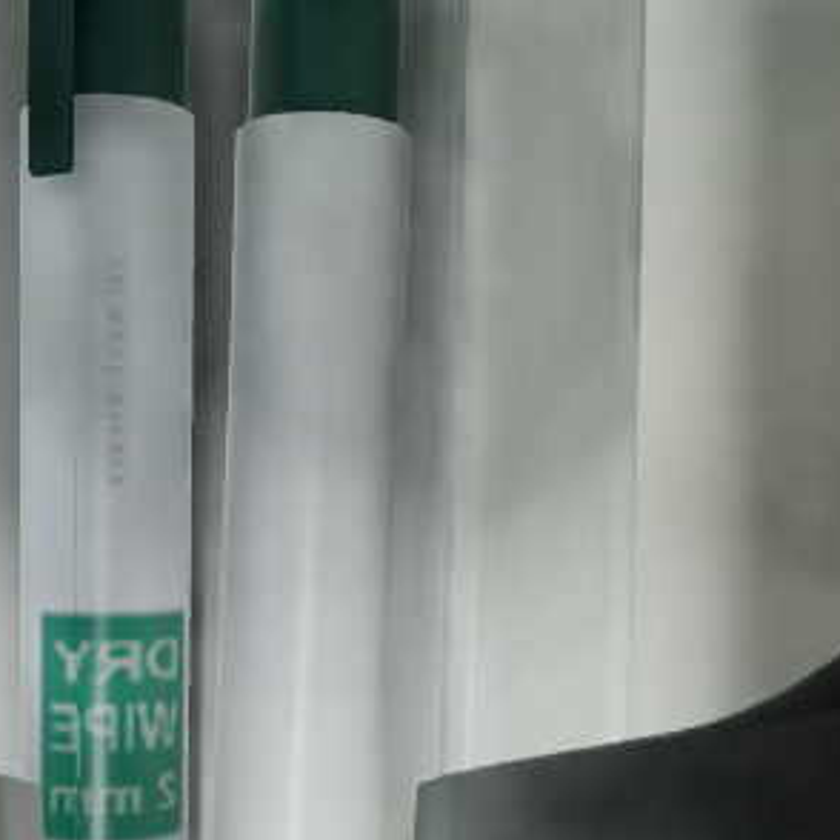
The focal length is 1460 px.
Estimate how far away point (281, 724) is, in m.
0.15
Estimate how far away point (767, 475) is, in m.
0.49
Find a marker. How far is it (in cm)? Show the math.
Position in the image: (92, 578)
Edge pixels: (20, 504), (190, 504)
Span in the image = 190 - 20 = 170 px
Actual span: about 1.7 cm
Depth = focal length * actual span / span in the image = 1460 * 1.7 / 170 = 14.6 cm
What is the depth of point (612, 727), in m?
0.16
